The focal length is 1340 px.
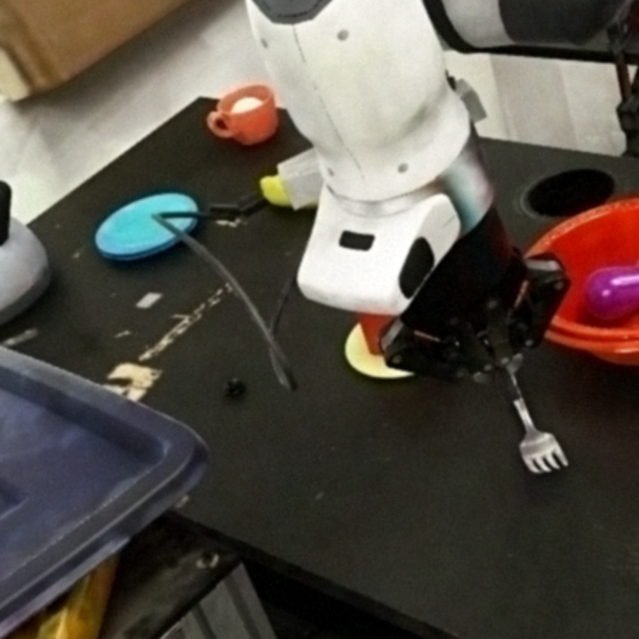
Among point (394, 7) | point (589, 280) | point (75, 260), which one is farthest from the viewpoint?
point (75, 260)

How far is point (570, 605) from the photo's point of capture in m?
0.763

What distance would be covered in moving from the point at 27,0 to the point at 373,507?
94.8cm

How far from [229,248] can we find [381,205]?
499 millimetres

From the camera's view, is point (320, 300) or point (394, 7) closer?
point (394, 7)

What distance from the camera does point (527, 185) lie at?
114.9 cm

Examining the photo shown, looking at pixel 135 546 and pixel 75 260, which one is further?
pixel 75 260

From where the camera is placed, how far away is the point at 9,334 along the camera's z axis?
1191mm

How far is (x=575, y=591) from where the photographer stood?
771 millimetres

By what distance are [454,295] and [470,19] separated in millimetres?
160

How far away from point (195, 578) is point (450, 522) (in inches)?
6.97

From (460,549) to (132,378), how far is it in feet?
1.184

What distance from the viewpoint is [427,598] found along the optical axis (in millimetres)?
799

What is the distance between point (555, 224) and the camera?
42.86 inches

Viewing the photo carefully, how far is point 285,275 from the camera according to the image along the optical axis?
3.743 feet

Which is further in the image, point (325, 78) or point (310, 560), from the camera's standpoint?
point (310, 560)

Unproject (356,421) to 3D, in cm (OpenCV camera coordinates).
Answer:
(2.6, 7.3, 95.4)

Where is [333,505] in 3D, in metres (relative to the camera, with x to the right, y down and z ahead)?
(0.009, 0.124, 0.890)

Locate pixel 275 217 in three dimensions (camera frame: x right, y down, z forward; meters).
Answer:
(-0.040, -0.093, 1.228)

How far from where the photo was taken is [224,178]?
131.9 cm

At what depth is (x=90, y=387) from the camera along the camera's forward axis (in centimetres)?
85.6

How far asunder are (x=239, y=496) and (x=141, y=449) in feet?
0.487

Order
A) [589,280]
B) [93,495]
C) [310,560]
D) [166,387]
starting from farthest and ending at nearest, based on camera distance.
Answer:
[166,387], [589,280], [310,560], [93,495]
